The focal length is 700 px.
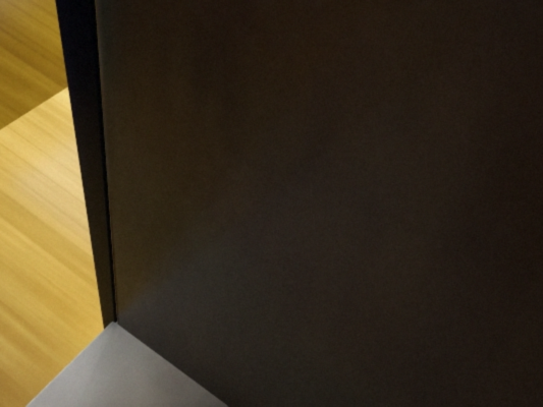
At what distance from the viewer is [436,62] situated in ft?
1.00

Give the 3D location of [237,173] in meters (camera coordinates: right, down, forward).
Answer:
(-0.021, -0.019, 0.440)

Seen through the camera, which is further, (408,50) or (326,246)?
(326,246)

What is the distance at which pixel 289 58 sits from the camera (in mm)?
355

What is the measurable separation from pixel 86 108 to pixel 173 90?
0.10 m

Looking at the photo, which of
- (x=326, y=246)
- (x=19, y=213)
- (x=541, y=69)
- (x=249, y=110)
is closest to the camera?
(x=541, y=69)

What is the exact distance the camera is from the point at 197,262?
54.0 centimetres

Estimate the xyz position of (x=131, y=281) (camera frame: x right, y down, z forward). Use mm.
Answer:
(-126, 70, 633)

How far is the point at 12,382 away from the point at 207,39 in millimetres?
1379

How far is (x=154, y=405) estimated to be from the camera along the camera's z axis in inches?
26.28

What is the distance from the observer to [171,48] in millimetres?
405

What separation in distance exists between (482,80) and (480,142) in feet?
0.11

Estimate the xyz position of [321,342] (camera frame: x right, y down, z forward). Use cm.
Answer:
(3.6, 10.0, 50.4)

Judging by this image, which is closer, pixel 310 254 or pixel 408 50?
pixel 408 50

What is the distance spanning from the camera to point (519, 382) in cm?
40.2

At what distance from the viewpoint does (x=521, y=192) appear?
321mm

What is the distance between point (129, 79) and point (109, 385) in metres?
0.35

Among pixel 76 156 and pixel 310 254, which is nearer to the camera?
pixel 310 254

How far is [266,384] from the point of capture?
59.9 cm

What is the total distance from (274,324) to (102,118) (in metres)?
0.20

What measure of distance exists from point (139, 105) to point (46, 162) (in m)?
1.61

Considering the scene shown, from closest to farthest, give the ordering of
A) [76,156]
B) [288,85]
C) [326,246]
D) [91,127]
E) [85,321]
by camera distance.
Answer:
1. [288,85]
2. [326,246]
3. [91,127]
4. [85,321]
5. [76,156]

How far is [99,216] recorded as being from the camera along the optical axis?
59.0cm
